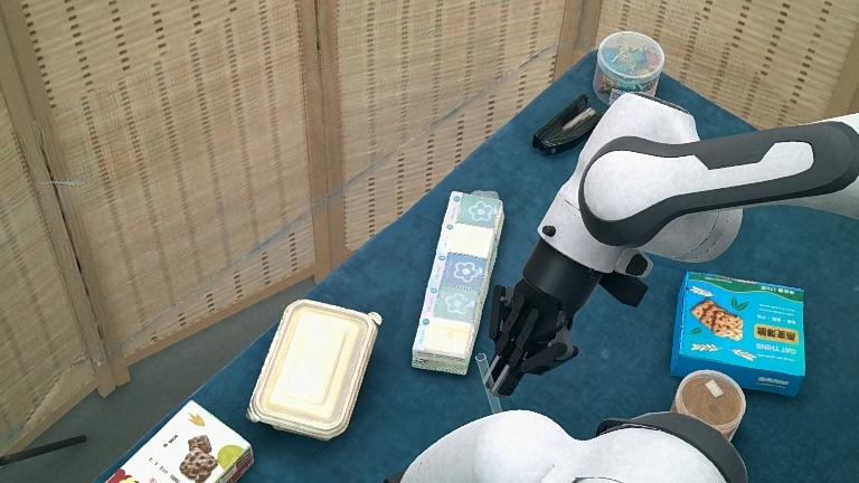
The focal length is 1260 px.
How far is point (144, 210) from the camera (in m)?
2.15
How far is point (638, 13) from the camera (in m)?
2.21
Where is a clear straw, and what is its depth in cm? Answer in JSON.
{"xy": [498, 409], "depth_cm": 134.7}
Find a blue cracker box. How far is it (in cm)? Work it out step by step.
Position in the image: (733, 322)
Opposite edges: (675, 322), (804, 343)
Apparent size = sqrt((804 - 675)^2 + (343 - 322)^2) = 131 px
Real size ≈ 16.3 cm
Depth = focal length * real size / apparent size = 1260 * 16.3 / 131 = 156.8 cm
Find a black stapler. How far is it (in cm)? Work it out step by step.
Position in the image: (564, 124)
Opposite edges: (555, 115), (580, 144)
Apparent size = sqrt((580 - 555)^2 + (144 - 115)^2) = 38 px
Real size ≈ 5.6 cm
Depth = focal length * real size / apparent size = 1260 * 5.6 / 38 = 185.7 cm
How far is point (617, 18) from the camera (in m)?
2.24
